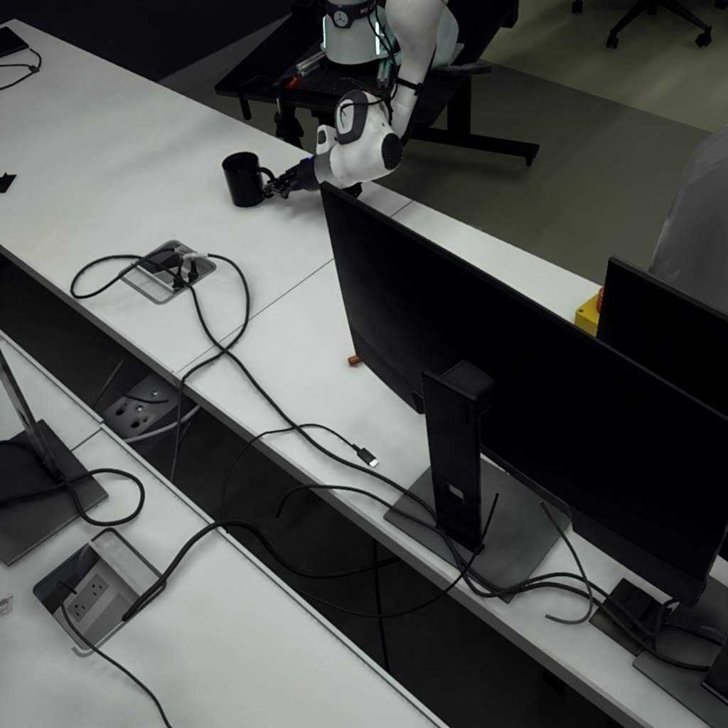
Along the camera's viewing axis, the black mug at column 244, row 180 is 1.76 metres out.
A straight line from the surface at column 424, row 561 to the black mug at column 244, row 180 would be 0.98 metres long.
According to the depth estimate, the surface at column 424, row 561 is 1.15 metres from the camera.
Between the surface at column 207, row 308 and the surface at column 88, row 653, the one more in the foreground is the surface at column 88, row 653.
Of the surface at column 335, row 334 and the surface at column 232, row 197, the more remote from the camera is the surface at column 232, row 197.
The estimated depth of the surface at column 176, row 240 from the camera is 1.75 metres.
